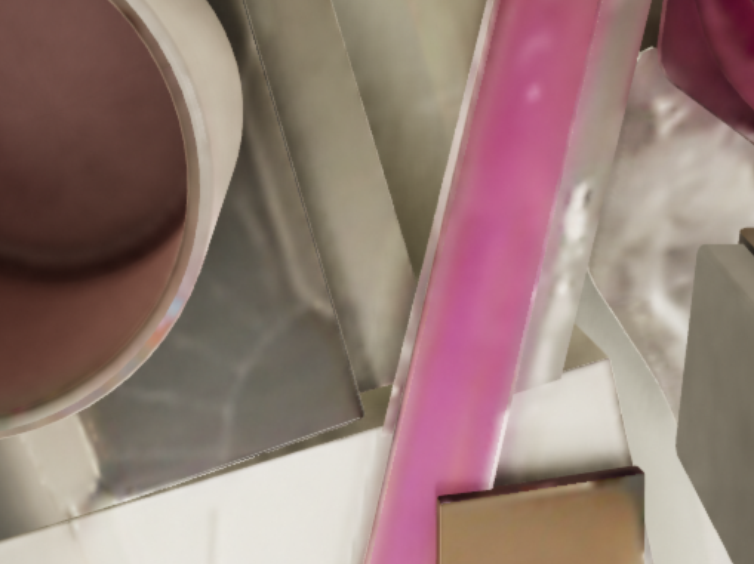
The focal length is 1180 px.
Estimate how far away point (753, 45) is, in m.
0.27
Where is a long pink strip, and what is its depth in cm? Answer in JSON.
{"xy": [462, 307], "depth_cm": 26.6}
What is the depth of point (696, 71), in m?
0.28
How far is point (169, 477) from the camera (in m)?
0.28
